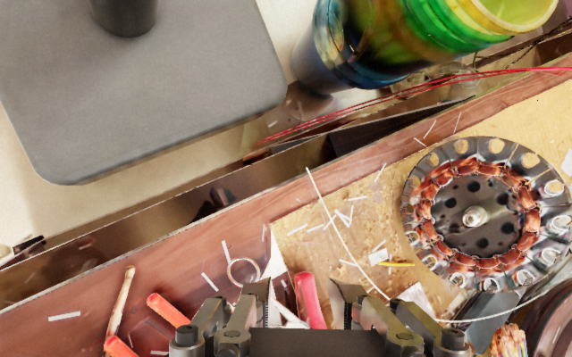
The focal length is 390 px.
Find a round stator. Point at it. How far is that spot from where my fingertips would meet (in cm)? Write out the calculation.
Where the fingertips would meet: at (299, 283), depth ≈ 22.8 cm
Round stator: at (483, 233), depth ≈ 32.3 cm
Forward = object depth - fingertip depth = 32.3 - 22.8 = 9.5 cm
Right of the fingertips ≈ 15.7 cm
Down from the fingertips ≈ -1.6 cm
Distance = √(forward² + right² + down²) = √(9.5² + 15.7² + (-1.6)²) = 18.4 cm
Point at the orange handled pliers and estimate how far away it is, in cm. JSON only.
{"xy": [175, 319], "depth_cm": 29.3}
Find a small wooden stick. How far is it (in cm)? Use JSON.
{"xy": [121, 306], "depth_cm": 28.8}
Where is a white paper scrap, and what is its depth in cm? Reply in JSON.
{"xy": [278, 266], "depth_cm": 33.2}
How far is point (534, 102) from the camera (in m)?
0.44
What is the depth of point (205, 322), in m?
0.12
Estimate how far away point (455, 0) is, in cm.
59.5
